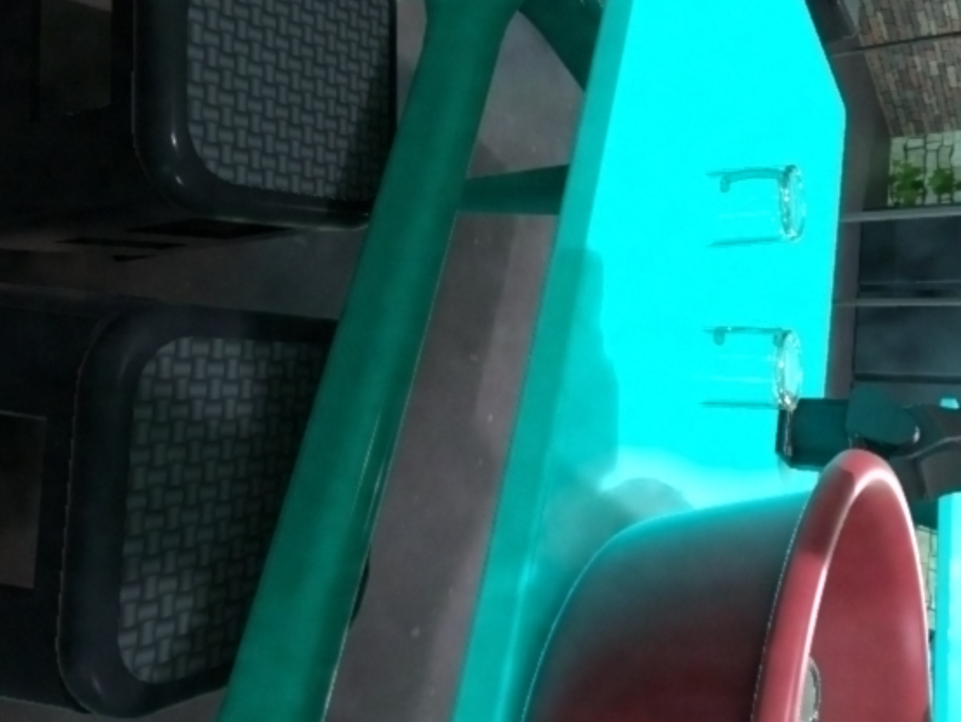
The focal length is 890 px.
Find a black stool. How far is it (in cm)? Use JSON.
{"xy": [155, 459], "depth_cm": 60.4}
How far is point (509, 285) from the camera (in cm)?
175.9
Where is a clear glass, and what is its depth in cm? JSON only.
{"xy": [720, 365], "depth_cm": 67.2}
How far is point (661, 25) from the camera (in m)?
0.673
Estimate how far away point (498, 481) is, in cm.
170.4
